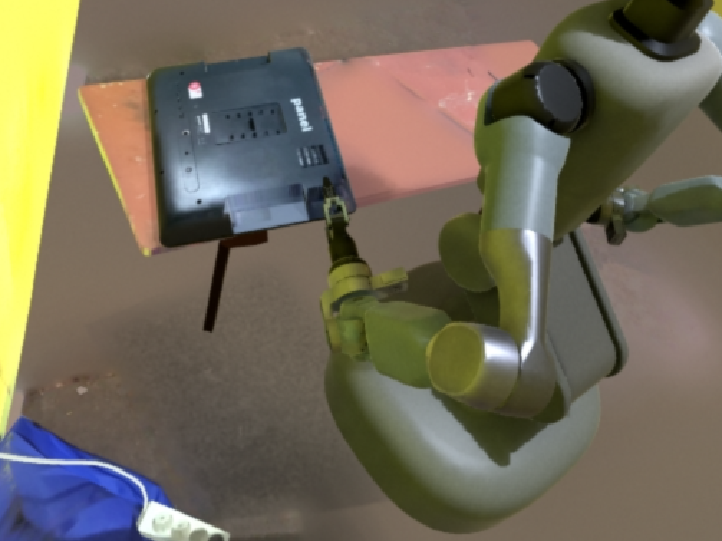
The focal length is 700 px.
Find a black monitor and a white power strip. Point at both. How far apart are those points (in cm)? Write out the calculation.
Black monitor: at (261, 162), depth ≈ 128.1 cm
White power strip: at (170, 533), depth ≈ 128.1 cm
Gap across the image ≈ 70.3 cm
Depth gap = 128.1 − 128.1 = 0.0 cm
Straight-line distance = √(gap across the image² + depth gap²) = √(70.3² + 0.0²) = 70.3 cm
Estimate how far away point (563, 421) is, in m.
1.46
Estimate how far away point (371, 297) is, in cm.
110.3
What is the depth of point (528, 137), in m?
0.85
